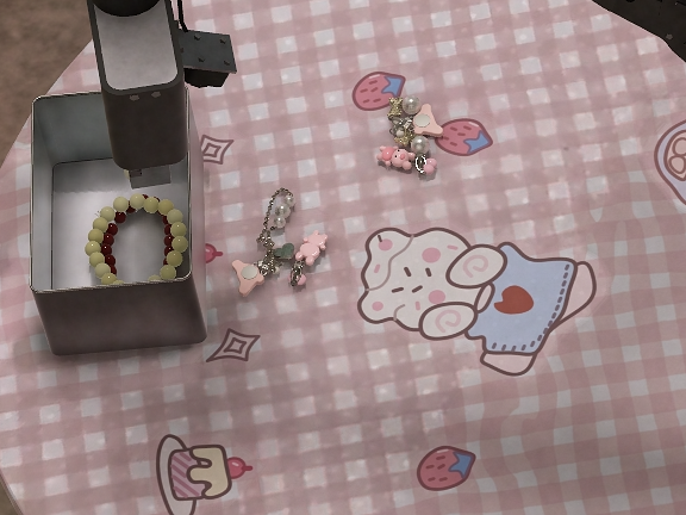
Operator: Quick one: depth of the pale yellow bead bracelet located at (182, 242)? Answer in feet.
Robot: That's 6.9 feet.
Operator: Camera-to-pink triangle charm located at (248, 272) range? Answer in feet.
Robot: Somewhere near 6.9 feet.
Operator: Give the 3D distance separating the pink pig charm located at (423, 166) and point (42, 172). Answer in feet.
Robot: It comes to 0.8 feet.
Operator: Tell me the distance from the camera to the pink pig charm located at (423, 166). Answer in feet.
Robot: 7.0 feet or so.
Operator: From where this photo was taken, how far away is point (288, 249)? Answer in feet.
Robot: 6.9 feet.
Operator: Give me the range from the camera to the dark red bead bracelet located at (106, 252). Answer in feet.
Robot: Maybe 6.9 feet.
Operator: Compute the norm of the vector from the dark red bead bracelet located at (106, 252) to the pink triangle charm located at (248, 272). Answer in feet.
Robot: It's about 0.3 feet.
Operator: how far away is point (42, 172) from the camera in this shot
Answer in feet.
Robot: Somewhere near 6.9 feet.
